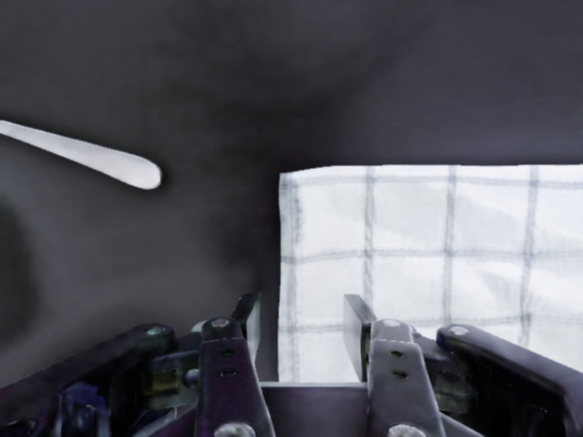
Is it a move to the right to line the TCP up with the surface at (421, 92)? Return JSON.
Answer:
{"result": true}
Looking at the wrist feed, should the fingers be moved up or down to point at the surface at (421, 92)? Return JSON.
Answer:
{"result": "up"}
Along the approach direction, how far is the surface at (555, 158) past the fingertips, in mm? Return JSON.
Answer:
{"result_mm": 17}
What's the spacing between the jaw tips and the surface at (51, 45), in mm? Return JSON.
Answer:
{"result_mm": 167}
